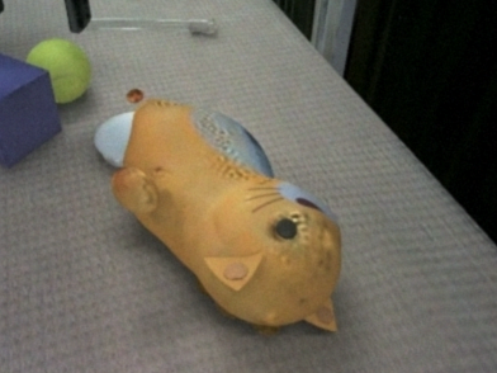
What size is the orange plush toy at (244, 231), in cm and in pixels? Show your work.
True span ≈ 20.2 cm
Endpoints: (132, 124), (334, 317)
Apparent span = sqrt((334 - 132)^2 + (317 - 124)^2) = 279 px
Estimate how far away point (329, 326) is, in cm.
35.8
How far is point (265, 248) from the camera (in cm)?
32.1
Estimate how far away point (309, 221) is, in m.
0.335
